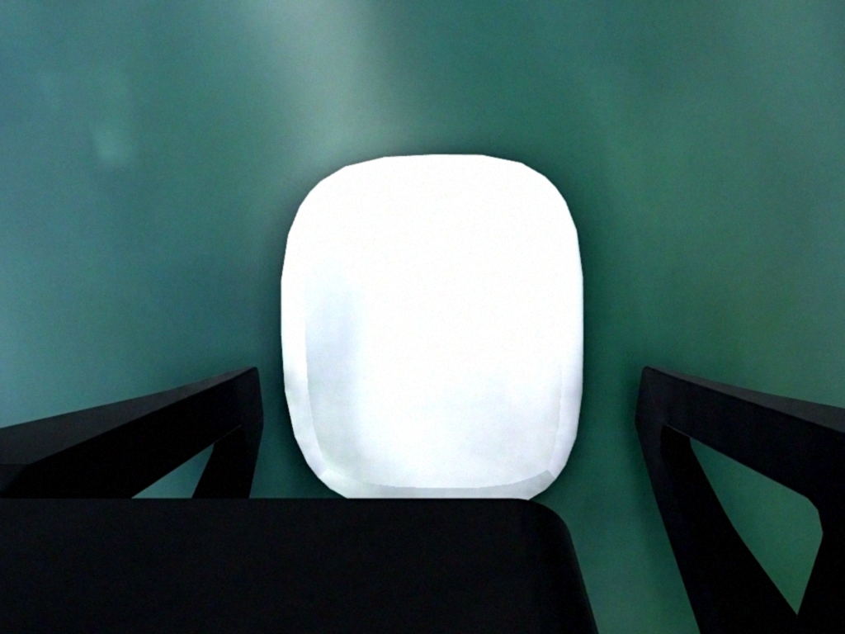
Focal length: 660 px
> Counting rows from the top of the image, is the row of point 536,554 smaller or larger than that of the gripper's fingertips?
larger
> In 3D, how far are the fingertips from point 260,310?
2.0 inches
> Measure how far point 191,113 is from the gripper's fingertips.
3.5 inches
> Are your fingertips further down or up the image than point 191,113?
down
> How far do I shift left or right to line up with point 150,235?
2.8 inches left
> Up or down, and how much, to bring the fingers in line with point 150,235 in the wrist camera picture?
1.0 inches up
